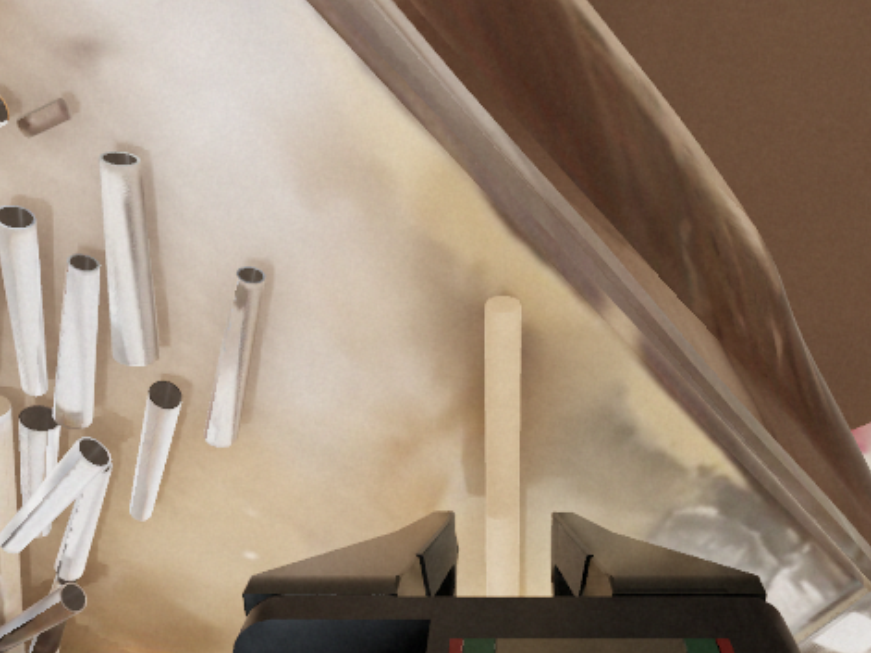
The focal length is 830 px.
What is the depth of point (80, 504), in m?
0.200
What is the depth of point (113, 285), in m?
0.161
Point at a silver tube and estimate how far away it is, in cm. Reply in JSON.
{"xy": [235, 372], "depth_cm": 17.3}
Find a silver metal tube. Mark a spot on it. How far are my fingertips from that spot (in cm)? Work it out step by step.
Where the fingertips would meet: at (504, 538), depth ≈ 18.9 cm
Silver metal tube: at (124, 245), depth ≈ 15.6 cm
Forward = object depth - fingertip depth = 15.6 - 18.9 = -3.3 cm
Right of the fingertips ≈ -7.1 cm
Down from the fingertips ≈ -5.9 cm
Distance = √(forward² + right² + down²) = √((-3.3)² + (-7.1)² + (-5.9)²) = 9.8 cm
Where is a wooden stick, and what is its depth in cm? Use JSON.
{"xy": [498, 565], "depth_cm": 20.8}
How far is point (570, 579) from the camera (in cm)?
14.7
